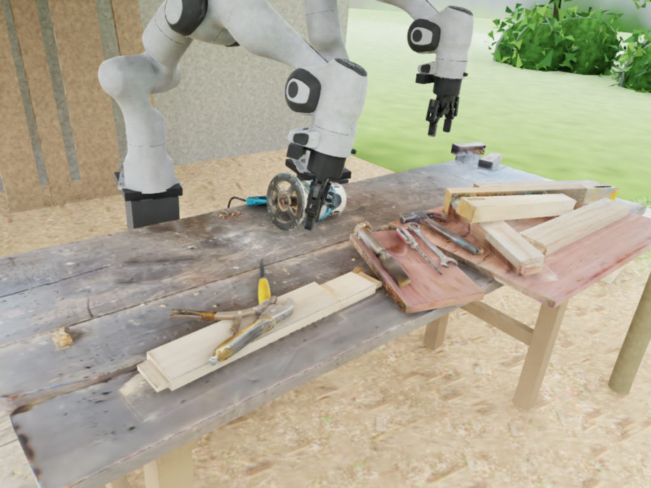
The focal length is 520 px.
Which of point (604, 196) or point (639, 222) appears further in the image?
point (604, 196)

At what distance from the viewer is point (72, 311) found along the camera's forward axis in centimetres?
103.1

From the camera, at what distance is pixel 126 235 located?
1351mm

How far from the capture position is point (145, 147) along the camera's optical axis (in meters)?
1.53

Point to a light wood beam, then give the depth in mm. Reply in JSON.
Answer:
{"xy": [491, 236], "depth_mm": 1368}

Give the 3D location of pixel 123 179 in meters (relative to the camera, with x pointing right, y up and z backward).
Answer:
(-0.635, 0.202, -1.642)

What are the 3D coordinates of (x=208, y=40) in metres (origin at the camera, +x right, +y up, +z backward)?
(-0.285, 0.494, -1.275)

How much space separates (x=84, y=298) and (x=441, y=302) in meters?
0.74

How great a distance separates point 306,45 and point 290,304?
1.937ft

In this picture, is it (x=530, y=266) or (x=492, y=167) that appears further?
(x=492, y=167)

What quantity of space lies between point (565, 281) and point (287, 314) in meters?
0.70

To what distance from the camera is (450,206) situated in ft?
5.15

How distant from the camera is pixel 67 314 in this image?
102.0cm

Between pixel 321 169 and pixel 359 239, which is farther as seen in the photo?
pixel 359 239

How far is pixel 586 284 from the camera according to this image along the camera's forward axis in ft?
4.13

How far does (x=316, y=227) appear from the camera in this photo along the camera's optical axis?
148.8 centimetres

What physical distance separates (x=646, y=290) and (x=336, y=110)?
1.67 m

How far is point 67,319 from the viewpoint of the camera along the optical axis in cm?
100.6
